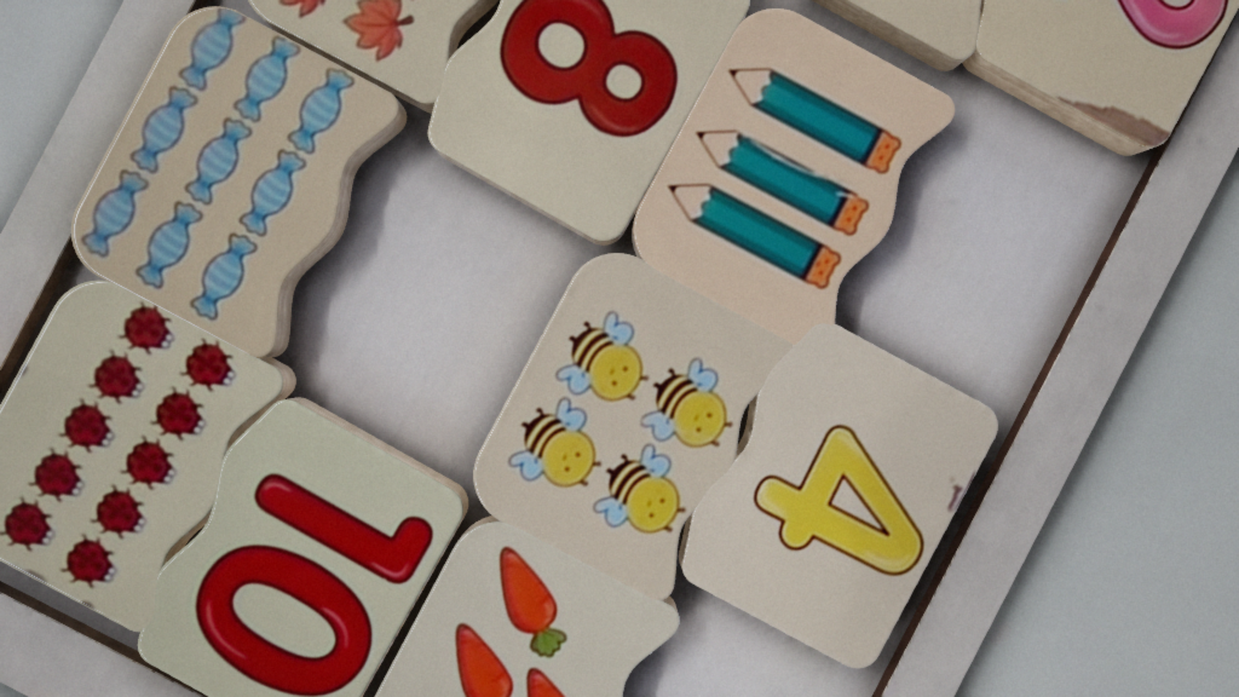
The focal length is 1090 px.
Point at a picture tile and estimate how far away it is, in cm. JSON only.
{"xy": [773, 238], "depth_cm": 13.1}
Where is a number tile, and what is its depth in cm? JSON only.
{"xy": [782, 551], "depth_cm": 13.1}
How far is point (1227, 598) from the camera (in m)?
0.141
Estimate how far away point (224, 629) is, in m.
0.130
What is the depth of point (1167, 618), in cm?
14.1
